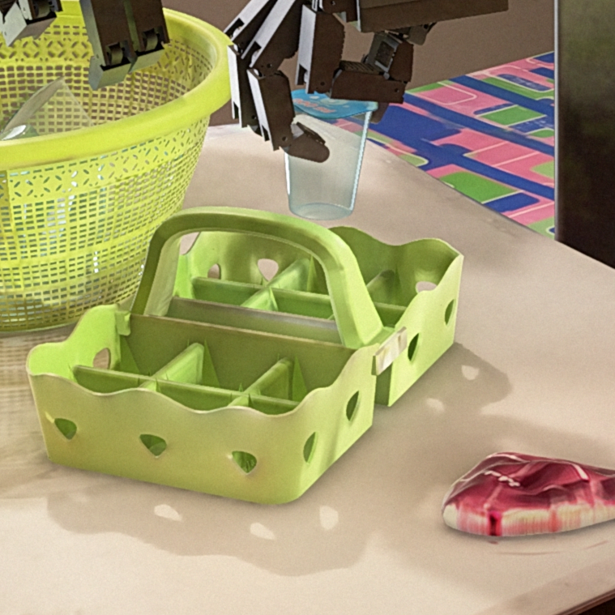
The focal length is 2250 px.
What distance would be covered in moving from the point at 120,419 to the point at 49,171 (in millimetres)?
228

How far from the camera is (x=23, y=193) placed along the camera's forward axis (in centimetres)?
154.9

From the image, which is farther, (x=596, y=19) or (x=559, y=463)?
(x=596, y=19)

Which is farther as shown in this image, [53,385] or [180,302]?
[180,302]

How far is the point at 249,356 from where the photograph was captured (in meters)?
1.489

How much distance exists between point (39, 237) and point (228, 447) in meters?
0.284

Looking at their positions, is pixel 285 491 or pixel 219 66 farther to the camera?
pixel 219 66

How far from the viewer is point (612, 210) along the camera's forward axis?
199.5 cm

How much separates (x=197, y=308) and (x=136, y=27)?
21.3 cm

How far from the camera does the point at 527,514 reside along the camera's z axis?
1.322m

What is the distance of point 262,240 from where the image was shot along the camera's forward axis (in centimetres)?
164.9

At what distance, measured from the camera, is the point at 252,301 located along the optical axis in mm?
1567

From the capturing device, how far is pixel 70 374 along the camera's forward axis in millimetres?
1475

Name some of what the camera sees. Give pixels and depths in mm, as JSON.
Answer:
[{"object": "green plastic basket", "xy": [92, 143], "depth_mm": 1529}, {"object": "green plastic caddy", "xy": [187, 412], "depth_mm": 1370}]

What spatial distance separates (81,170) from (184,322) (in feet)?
0.452

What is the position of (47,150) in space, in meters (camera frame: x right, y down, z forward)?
(-0.175, -0.106, 1.517)

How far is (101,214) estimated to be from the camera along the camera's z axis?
158.8cm

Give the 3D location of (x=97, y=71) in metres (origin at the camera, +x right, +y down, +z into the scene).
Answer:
(-0.149, -0.167, 1.600)
